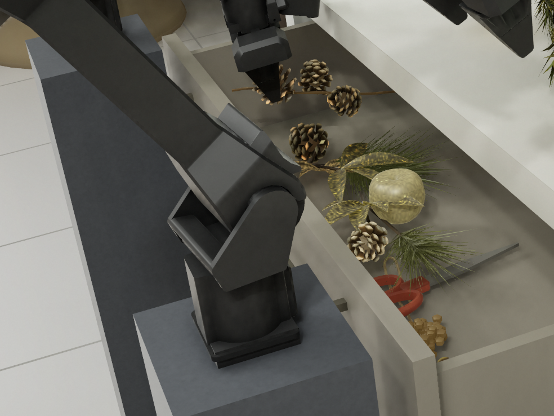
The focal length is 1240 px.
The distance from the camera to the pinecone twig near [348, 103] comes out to 5 feet.
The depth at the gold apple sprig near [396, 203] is 4 feet.
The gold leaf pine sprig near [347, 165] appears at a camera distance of 5 feet.
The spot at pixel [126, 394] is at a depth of 5 feet.
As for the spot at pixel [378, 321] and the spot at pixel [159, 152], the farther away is the spot at pixel [159, 152].
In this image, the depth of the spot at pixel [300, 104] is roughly 5 feet.
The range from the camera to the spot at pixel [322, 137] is 5 feet.
